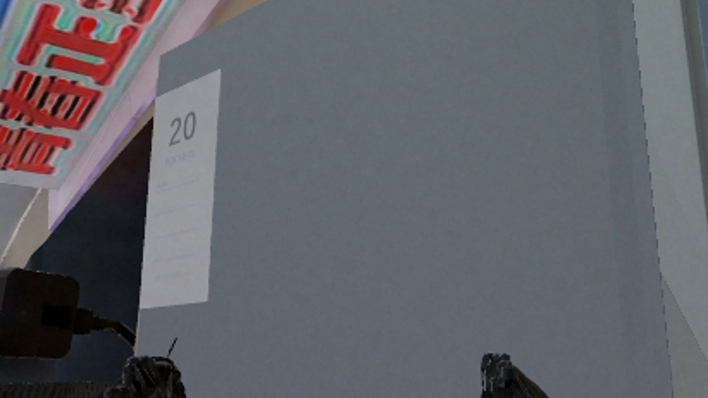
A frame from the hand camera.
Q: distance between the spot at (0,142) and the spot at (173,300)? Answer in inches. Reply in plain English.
The distance of the spot at (0,142) from the spot at (173,300) is about 16.1 inches.
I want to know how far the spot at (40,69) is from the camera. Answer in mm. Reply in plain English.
The depth of the spot at (40,69) is 532 millimeters.
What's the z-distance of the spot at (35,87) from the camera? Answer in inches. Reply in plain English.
The estimated depth of the spot at (35,87) from the camera is 21.6 inches.
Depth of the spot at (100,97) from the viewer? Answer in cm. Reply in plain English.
Relative to the camera, the spot at (100,97) sits at a depth of 57.8 centimeters.
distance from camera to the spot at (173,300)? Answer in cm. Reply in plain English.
Along the camera's viewing axis, the spot at (173,300) is 27.8 centimeters out.
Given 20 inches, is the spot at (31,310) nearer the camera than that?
yep
